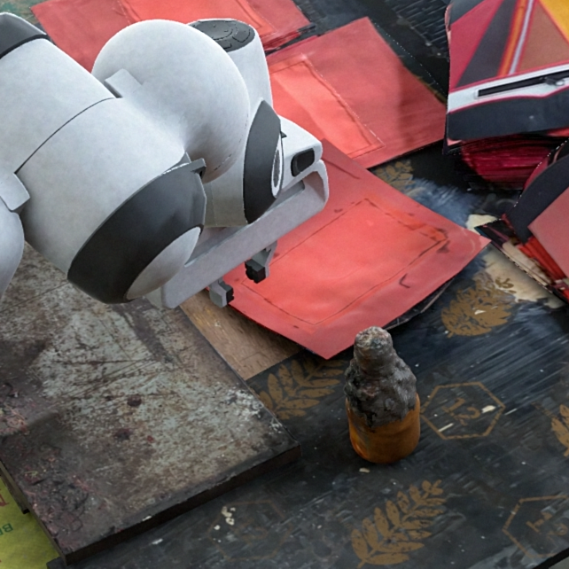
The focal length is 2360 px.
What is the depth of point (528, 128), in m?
2.29
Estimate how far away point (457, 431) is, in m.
2.07
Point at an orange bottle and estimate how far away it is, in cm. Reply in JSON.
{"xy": [378, 393], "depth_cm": 200.0}
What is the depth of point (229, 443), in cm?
205.1
